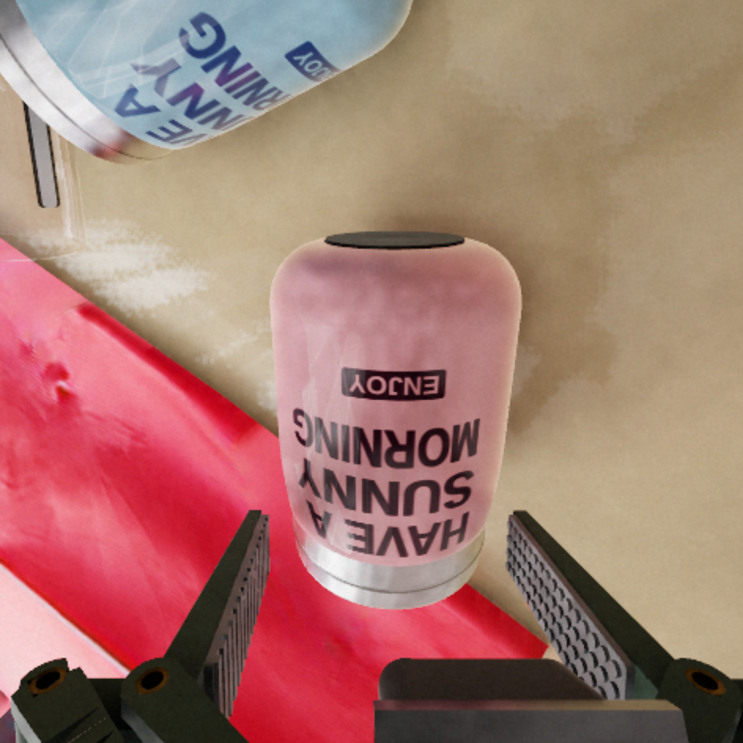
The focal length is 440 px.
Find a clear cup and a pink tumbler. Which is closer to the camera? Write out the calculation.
Clear cup: at (13, 183), depth ~ 18.7 cm
Pink tumbler: at (364, 510), depth ~ 13.4 cm
Depths: 13.4 < 18.7
Answer: pink tumbler
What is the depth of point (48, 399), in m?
0.275
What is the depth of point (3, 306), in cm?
26.3
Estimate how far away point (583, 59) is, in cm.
14.7
